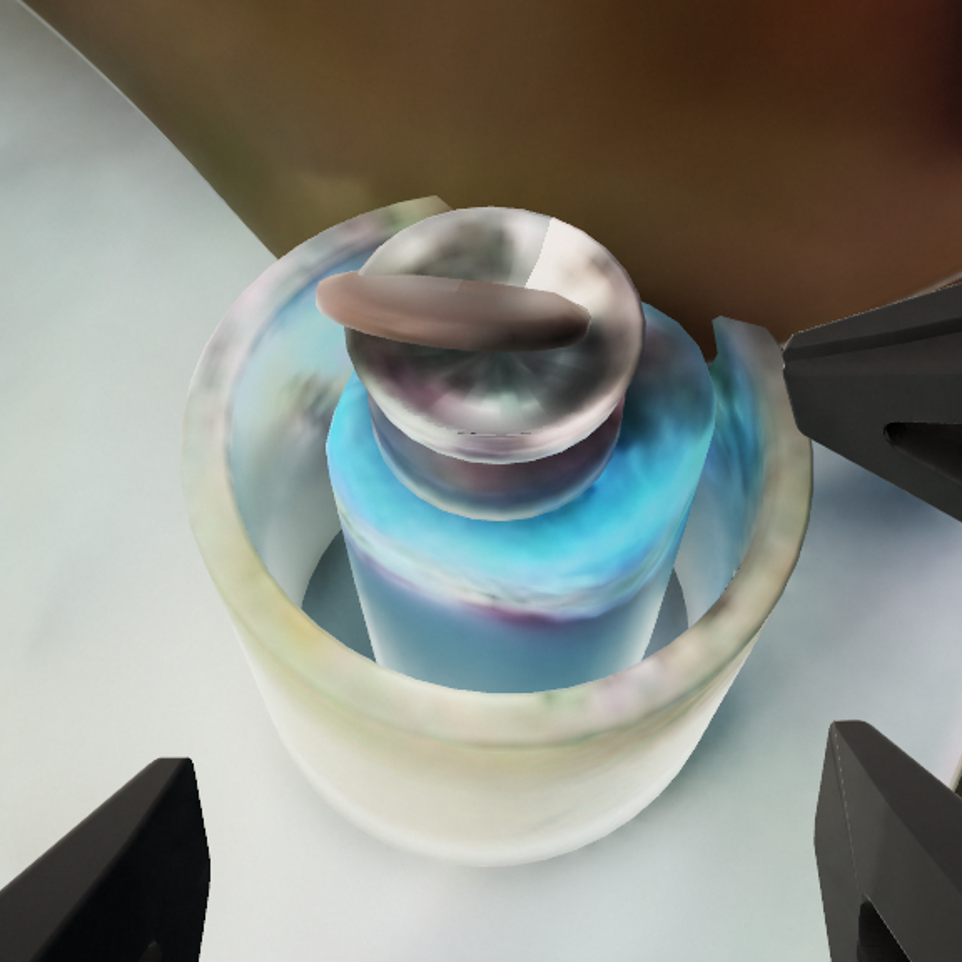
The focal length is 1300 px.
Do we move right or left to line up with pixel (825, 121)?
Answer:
right
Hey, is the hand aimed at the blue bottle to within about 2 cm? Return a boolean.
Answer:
true
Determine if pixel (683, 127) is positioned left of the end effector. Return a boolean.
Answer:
false
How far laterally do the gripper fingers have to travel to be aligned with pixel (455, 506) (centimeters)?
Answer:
0.8 cm to the left
